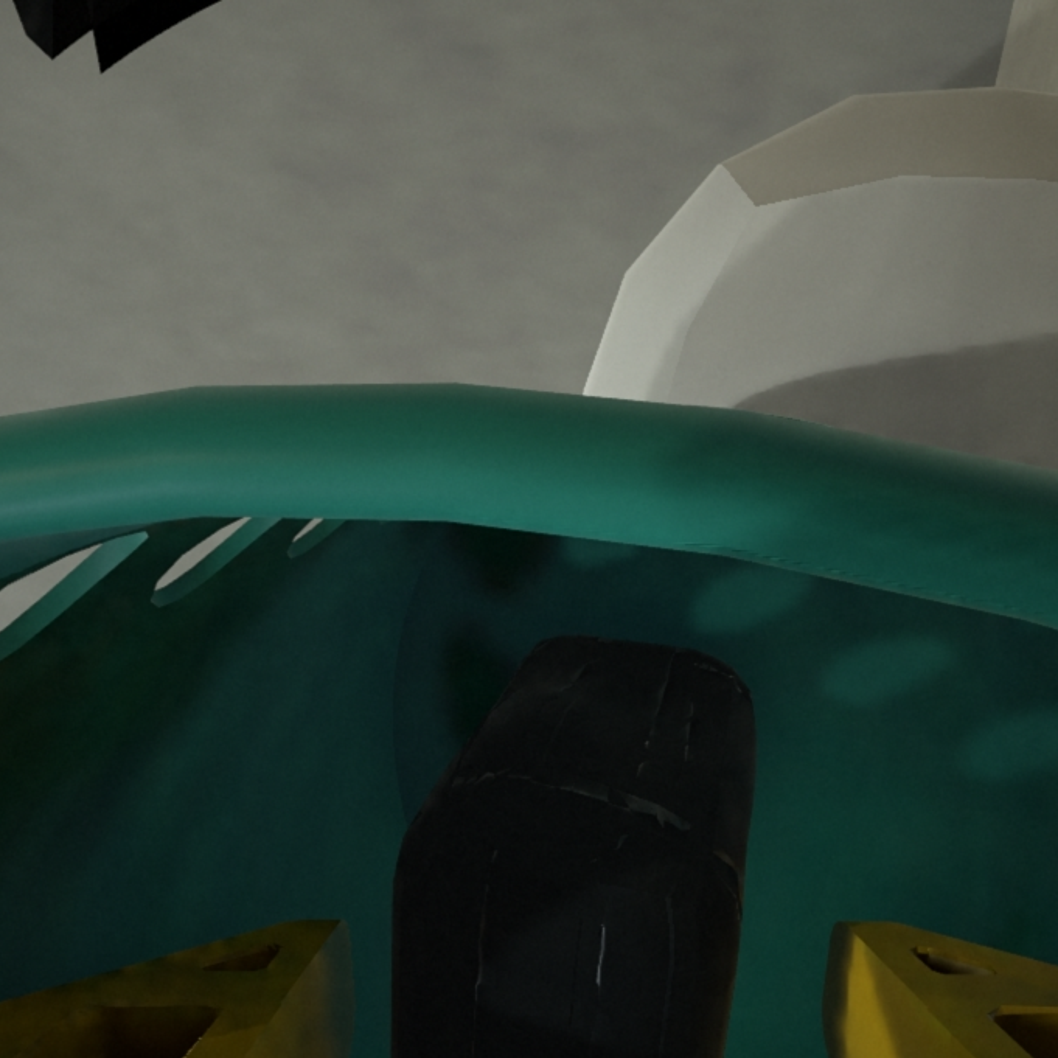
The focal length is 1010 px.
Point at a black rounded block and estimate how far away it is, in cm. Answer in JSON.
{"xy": [499, 1029], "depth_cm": 8.5}
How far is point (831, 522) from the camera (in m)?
0.03
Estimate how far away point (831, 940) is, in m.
0.10
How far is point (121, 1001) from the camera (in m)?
0.08
